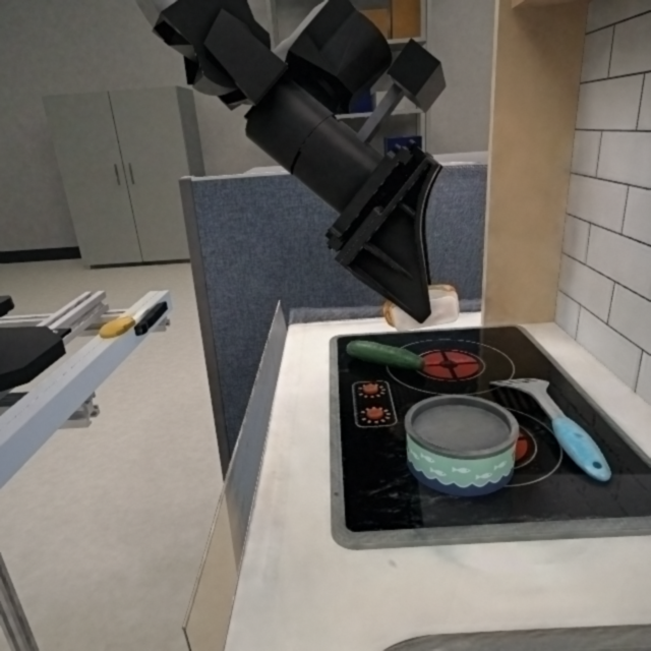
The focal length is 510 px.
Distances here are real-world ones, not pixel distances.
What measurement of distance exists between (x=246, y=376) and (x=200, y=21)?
1.650 ft

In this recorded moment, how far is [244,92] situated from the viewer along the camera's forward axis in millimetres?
349

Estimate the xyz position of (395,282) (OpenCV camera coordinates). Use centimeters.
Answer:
(5.4, -3.4, 39.4)

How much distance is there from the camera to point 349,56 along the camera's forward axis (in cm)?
37.8

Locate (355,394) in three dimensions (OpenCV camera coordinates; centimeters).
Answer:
(2.4, 5.5, 40.2)

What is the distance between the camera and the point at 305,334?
537 millimetres

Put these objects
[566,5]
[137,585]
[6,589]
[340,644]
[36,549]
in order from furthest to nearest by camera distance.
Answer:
[36,549] → [137,585] → [6,589] → [566,5] → [340,644]

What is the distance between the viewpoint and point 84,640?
0.97 m

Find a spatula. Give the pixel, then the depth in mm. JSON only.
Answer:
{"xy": [585, 457], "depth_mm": 298}

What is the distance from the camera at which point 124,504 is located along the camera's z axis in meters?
1.33

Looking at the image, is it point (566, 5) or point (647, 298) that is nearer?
point (647, 298)

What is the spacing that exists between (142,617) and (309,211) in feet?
2.87

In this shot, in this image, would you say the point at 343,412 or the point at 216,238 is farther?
the point at 216,238

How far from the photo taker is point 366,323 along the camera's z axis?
1.812 feet

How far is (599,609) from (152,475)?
4.553 feet

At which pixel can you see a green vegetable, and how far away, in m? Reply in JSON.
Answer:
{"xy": [377, 351], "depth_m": 0.439}

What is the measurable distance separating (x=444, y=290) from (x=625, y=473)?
17.9 centimetres

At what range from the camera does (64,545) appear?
120.2 centimetres

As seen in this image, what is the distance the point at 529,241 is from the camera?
48.9 centimetres
